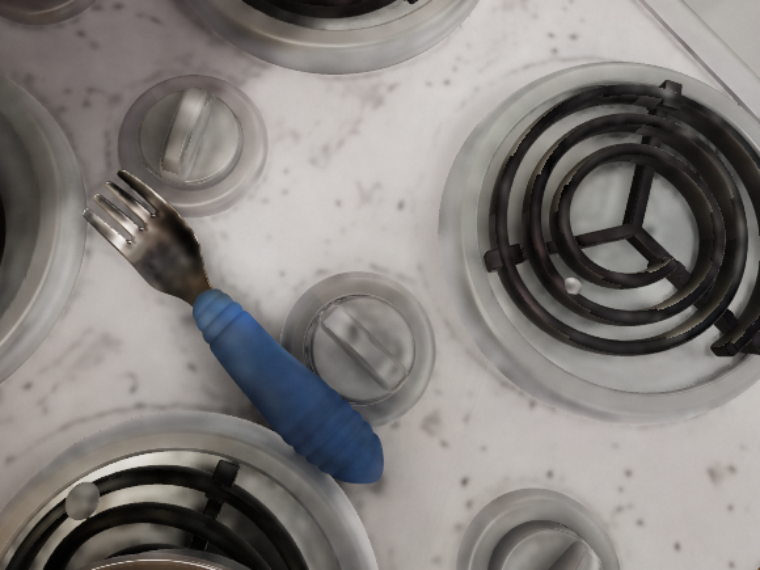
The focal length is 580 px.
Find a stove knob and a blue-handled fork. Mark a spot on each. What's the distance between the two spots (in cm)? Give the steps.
Stove knob: at (551, 557), depth ≈ 18.1 cm
Blue-handled fork: at (270, 391), depth ≈ 17.9 cm
Offset in the image plane ≈ 10.2 cm
Depth offset = 18.1 − 17.9 = 0.2 cm
Total distance = √(offset in the image plane² + depth offset²) = √(10.2² + 0.2²) = 10.2 cm
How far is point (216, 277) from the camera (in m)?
0.20
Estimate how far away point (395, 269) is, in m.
0.21
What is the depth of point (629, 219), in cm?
20.1
